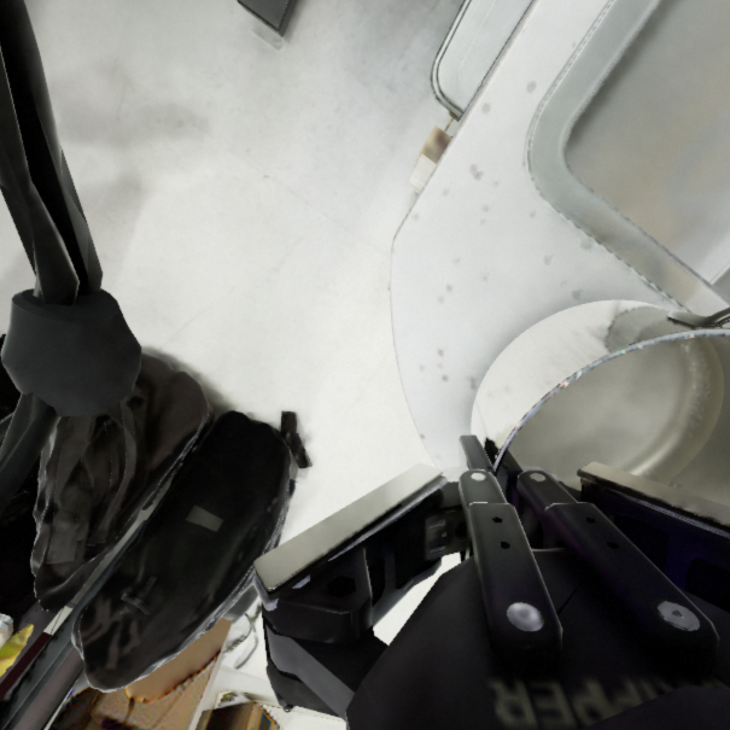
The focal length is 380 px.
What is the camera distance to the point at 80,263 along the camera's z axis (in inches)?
2.55

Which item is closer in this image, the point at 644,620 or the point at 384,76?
the point at 644,620

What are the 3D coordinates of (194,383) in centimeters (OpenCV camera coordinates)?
(-34.1, 3.9, 80.4)

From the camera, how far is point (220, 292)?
781 mm

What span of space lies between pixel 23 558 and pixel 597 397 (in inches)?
31.68

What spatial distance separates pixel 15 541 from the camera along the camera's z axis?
620mm

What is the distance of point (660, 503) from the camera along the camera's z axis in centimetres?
9.3

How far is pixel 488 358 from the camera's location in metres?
0.18

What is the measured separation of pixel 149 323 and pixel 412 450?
2.079 feet

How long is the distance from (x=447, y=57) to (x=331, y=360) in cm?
62.0

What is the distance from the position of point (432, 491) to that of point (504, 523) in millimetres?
26

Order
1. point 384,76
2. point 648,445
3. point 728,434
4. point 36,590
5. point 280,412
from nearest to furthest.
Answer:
point 728,434, point 648,445, point 36,590, point 384,76, point 280,412

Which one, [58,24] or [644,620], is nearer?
[644,620]

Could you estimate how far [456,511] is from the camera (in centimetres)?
11.1

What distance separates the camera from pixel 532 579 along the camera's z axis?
0.07 meters

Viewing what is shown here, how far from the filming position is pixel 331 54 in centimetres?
60.4

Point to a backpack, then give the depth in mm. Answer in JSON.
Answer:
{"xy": [223, 524], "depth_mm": 741}

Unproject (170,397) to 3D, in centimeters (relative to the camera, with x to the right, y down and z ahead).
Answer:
(-35.7, 6.2, 73.9)
